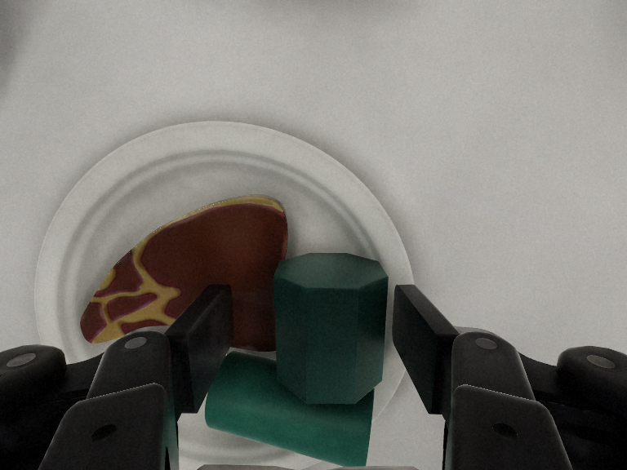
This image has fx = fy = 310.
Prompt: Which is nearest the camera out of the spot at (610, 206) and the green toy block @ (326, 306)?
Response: the green toy block @ (326, 306)

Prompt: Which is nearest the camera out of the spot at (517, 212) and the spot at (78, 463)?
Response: the spot at (78, 463)

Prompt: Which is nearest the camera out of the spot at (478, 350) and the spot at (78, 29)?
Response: the spot at (478, 350)

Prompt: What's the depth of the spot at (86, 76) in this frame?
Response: 12.3 cm

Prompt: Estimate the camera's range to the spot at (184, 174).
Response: 12.0 cm

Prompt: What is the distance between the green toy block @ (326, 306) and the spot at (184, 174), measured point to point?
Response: 7.6 cm

